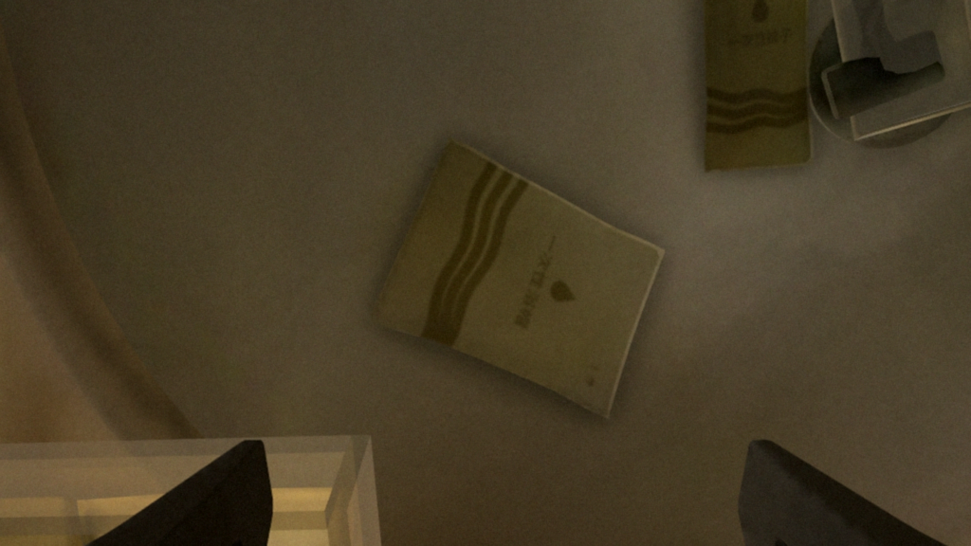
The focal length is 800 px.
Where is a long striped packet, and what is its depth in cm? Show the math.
Position in the image: (771, 118)
Edges: (705, 86), (809, 86)
Size in pixels = 809 − 705 = 104 px
Real size ≈ 4.2 cm
Depth = focal length × real size ÷ size in pixels = 800 × 4.2 ÷ 104 = 32.3 cm
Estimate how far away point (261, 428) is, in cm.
23.8
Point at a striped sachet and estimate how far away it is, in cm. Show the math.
Position in the image: (561, 280)
Edges: (409, 228), (637, 325)
Size in pixels = √((637 − 409)² + (325 − 228)²) = 248 px
Real size ≈ 9.6 cm
Depth = focal length × real size ÷ size in pixels = 800 × 9.6 ÷ 248 = 31.0 cm
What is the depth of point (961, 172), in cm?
31.8
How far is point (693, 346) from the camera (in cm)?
32.3
